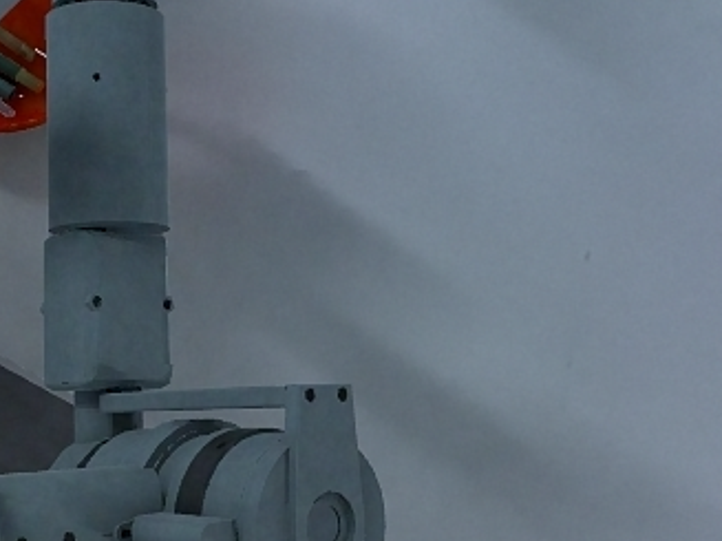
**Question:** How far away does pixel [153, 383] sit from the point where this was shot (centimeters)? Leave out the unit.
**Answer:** 54

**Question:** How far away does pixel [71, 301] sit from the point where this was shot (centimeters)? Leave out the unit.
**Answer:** 52

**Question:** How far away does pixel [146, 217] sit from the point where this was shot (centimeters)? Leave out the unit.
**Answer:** 53

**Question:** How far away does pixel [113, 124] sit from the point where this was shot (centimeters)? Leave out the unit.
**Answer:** 52

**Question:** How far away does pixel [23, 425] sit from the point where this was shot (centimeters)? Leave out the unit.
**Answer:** 163

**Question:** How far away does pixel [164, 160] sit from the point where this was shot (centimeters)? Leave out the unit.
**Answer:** 54

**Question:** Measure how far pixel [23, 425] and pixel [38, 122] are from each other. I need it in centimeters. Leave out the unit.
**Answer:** 85

